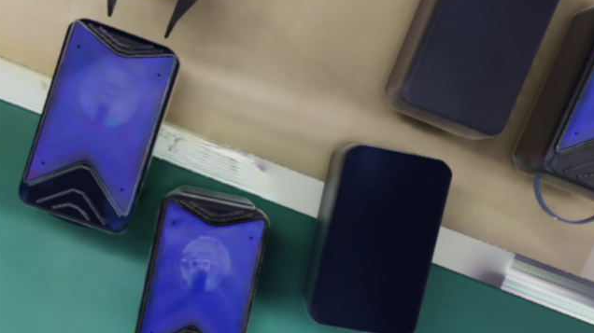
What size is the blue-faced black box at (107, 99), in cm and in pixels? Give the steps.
Actual size ≈ 23.5 cm
Edges: (67, 222), (129, 32)
Size in pixels = √((129 - 67)² + (222 - 32)²) = 200 px
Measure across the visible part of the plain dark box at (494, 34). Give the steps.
Actual size ≈ 16.0 cm
Edges: (418, 2), (536, 53)
Size in pixels = √((536 - 418)² + (53 - 2)²) = 129 px
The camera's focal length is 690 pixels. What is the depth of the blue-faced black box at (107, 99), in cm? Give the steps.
Distance from the camera = focal length · actual size / size in pixels = 690 · 23.5 / 200 = 81.1 cm
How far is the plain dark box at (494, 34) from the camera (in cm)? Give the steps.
Distance from the camera = focal length · actual size / size in pixels = 690 · 16.0 / 129 = 85.6 cm
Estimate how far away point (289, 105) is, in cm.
92.6
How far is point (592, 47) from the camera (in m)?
0.84
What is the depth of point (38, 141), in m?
0.82
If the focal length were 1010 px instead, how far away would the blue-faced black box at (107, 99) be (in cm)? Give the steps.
Distance from the camera = focal length · actual size / size in pixels = 1010 · 23.5 / 200 = 118.7 cm
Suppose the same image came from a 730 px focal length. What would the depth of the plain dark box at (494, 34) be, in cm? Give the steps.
Distance from the camera = focal length · actual size / size in pixels = 730 · 16.0 / 129 = 90.5 cm
